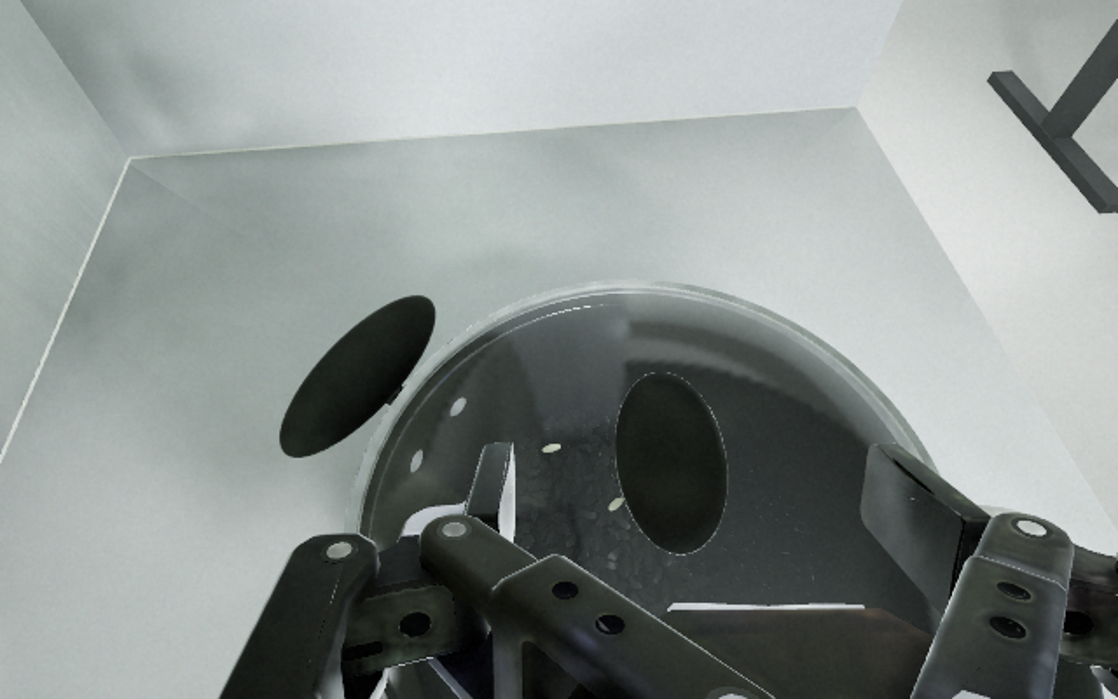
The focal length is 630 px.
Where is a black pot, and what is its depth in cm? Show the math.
Pixel: (365, 385)
Endpoints: (284, 452), (432, 304)
Span in pixels = sqrt((432 - 284)^2 + (452 - 304)^2) = 209 px
Real span: about 9.7 cm
Distance = focal length * real span / span in pixels = 630 * 9.7 / 209 = 29.2 cm
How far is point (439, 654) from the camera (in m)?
0.109
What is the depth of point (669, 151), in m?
0.530
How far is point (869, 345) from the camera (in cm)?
41.7
